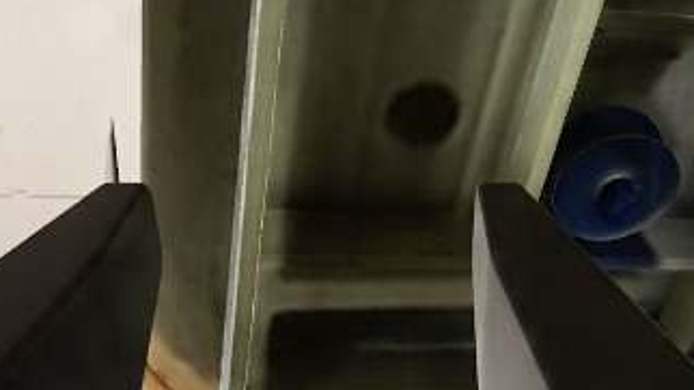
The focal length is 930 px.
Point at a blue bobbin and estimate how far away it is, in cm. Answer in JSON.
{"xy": [617, 156], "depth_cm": 14.4}
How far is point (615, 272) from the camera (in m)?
0.174
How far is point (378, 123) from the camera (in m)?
0.144
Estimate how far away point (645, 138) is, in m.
0.143
